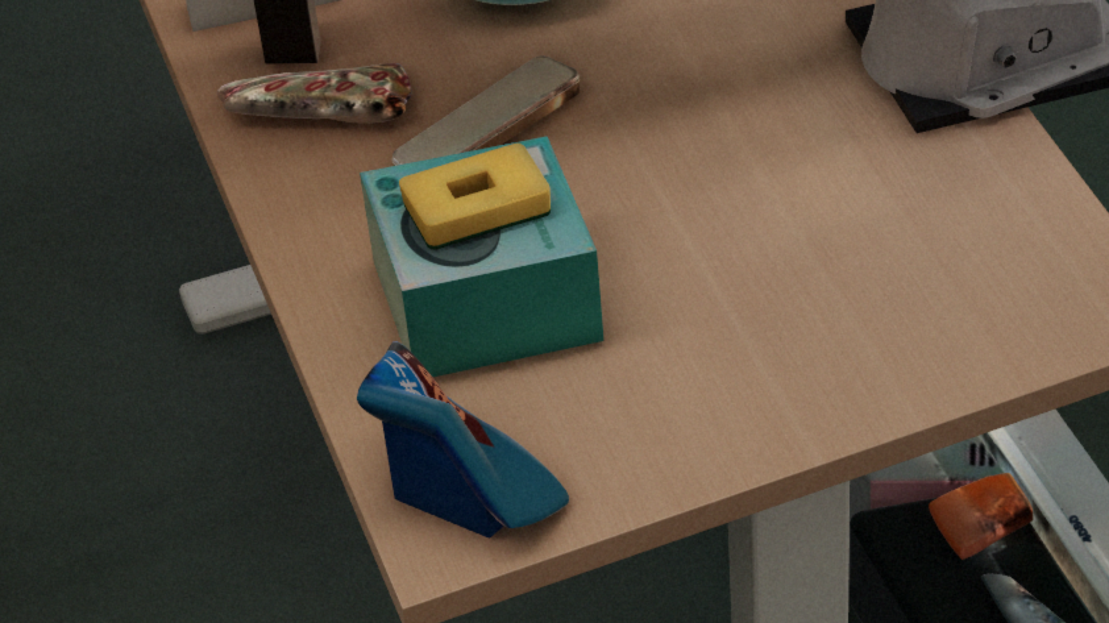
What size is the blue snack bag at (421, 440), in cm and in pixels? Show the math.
Physical size ≈ 15.2 cm
Endpoints: (359, 388), (523, 526)
Size in pixels = √((523 - 359)² + (526 - 388)²) = 214 px
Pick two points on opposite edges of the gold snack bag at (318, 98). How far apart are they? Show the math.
Physical size ≈ 16.0 cm
Endpoints: (223, 107), (412, 90)
Size in pixels = √((412 - 223)² + (107 - 90)²) = 190 px
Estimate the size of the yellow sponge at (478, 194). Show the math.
Physical size ≈ 10.5 cm
Endpoints: (410, 215), (542, 176)
Size in pixels = √((542 - 410)² + (215 - 176)²) = 138 px
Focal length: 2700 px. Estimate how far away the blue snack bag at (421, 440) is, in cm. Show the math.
Depth = focal length × physical size / size in pixels = 2700 × 15.2 / 214 = 191.8 cm
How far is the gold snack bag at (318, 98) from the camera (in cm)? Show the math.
Depth = focal length × physical size / size in pixels = 2700 × 16.0 / 190 = 227.4 cm
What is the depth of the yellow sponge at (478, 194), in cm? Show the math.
Depth = focal length × physical size / size in pixels = 2700 × 10.5 / 138 = 205.4 cm
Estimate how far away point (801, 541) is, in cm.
217.1
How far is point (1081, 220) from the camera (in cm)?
216.5
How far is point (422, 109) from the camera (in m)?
2.31
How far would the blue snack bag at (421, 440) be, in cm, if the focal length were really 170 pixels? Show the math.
Depth = focal length × physical size / size in pixels = 170 × 15.2 / 214 = 12.1 cm
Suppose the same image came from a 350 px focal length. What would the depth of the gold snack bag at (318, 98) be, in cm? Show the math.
Depth = focal length × physical size / size in pixels = 350 × 16.0 / 190 = 29.5 cm
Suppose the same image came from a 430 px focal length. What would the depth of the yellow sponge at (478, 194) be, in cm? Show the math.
Depth = focal length × physical size / size in pixels = 430 × 10.5 / 138 = 32.7 cm
